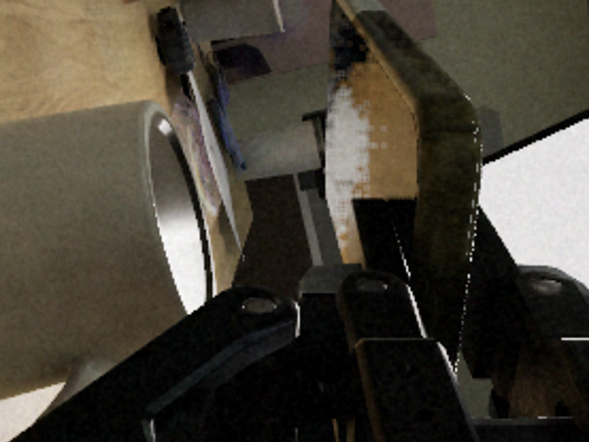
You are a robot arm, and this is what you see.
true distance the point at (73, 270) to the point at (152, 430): 10.1 centimetres
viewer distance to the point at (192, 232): 23.9 centimetres
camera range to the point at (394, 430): 8.6 centimetres
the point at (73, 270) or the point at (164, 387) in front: the point at (164, 387)
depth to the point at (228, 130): 124.5 centimetres
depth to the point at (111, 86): 68.2 centimetres
